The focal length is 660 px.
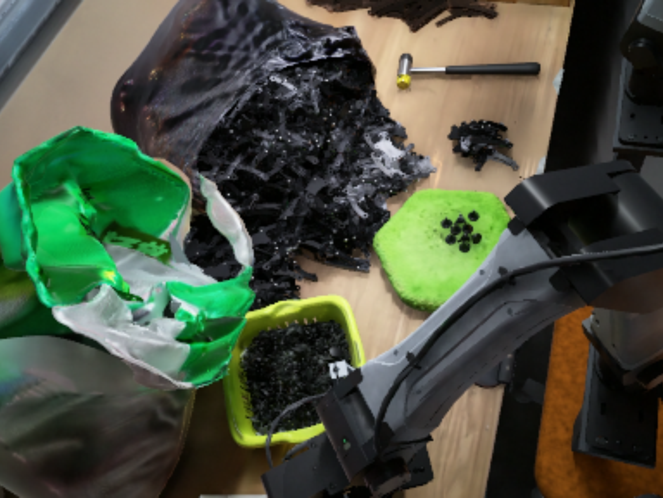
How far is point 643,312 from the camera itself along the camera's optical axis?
0.45 m

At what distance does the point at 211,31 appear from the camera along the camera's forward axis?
3.180 feet

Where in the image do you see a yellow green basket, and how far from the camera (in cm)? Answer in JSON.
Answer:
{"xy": [289, 310], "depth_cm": 86.8}

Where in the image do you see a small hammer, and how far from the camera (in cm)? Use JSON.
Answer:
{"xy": [529, 68], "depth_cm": 105.1}

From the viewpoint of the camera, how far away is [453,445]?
2.610ft

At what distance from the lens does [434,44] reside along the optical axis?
1.14 meters

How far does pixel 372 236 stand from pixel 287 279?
0.440ft

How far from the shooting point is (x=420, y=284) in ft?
2.88

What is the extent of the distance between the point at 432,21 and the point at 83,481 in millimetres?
911

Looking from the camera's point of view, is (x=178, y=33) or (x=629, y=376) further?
(x=178, y=33)

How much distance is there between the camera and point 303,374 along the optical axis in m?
0.84

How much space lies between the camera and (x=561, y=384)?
111.9 centimetres

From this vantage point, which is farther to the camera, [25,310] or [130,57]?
[130,57]

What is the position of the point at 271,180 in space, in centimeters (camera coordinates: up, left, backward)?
(9.7, 8.5, -94.2)

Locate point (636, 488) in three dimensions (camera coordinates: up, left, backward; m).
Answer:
(-0.369, -0.471, -1.019)

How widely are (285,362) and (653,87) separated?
639 millimetres

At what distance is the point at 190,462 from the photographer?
33.25 inches

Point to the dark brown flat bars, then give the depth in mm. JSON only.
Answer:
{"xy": [475, 9], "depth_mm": 1150}

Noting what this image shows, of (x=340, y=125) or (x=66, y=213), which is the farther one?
(x=340, y=125)

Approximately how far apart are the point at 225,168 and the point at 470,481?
51.8 cm
